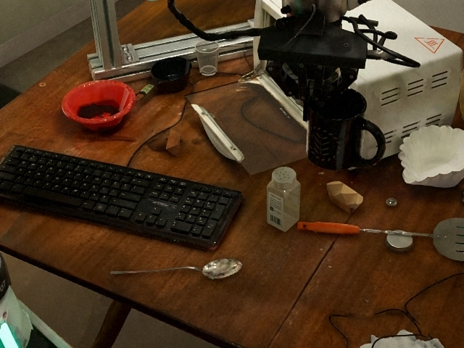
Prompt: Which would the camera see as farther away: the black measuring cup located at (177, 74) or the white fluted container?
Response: black measuring cup

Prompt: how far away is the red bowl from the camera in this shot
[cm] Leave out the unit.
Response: 160

